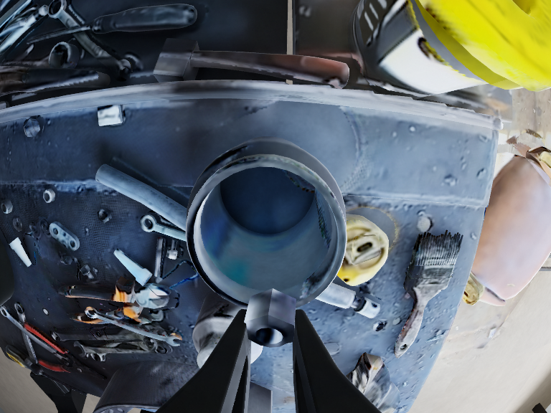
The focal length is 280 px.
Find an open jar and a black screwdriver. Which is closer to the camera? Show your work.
Open jar: pixel (266, 235), depth ≈ 23.5 cm
Black screwdriver: pixel (186, 16), depth ≈ 18.0 cm
Depths: 18.0 < 23.5
Closer: black screwdriver
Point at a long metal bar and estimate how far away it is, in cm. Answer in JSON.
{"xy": [155, 199], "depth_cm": 21.8}
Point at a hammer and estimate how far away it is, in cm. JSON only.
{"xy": [181, 64], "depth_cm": 17.2}
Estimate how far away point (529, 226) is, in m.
0.541
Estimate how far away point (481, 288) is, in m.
0.621
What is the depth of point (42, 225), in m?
0.241
